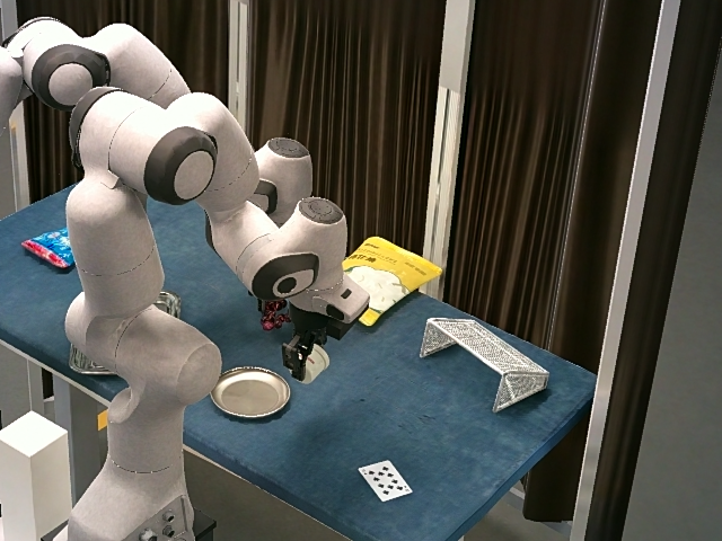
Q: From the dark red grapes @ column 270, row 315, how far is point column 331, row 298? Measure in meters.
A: 0.4
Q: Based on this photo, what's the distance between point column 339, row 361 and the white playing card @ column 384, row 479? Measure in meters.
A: 0.3
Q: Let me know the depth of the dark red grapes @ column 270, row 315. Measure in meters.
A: 2.8
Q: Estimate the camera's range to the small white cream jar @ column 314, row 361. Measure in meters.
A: 2.6
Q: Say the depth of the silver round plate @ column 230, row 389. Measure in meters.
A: 2.7
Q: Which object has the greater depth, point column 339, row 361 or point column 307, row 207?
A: point column 339, row 361
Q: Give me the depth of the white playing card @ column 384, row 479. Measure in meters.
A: 2.5
